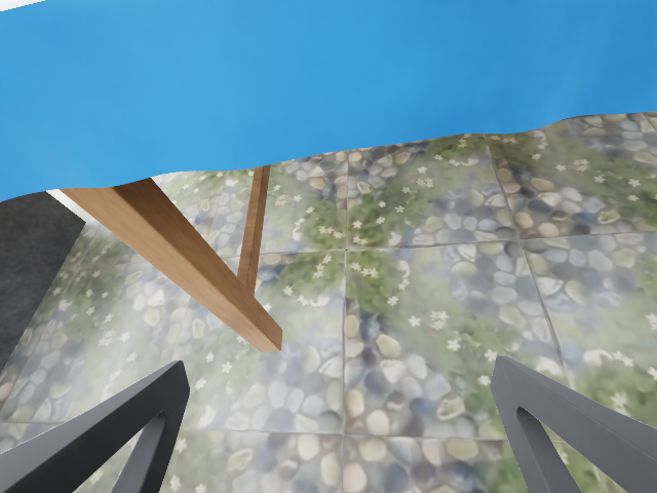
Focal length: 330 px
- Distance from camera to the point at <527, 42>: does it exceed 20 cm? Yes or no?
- no
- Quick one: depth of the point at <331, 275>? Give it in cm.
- approximately 80.2 cm
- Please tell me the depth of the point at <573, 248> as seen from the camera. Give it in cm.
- approximately 73.0 cm
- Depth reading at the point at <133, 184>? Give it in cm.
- approximately 32.3 cm
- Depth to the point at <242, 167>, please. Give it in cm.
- approximately 16.2 cm
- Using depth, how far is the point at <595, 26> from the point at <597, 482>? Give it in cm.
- approximately 68.0 cm
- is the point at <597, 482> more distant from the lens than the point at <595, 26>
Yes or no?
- yes
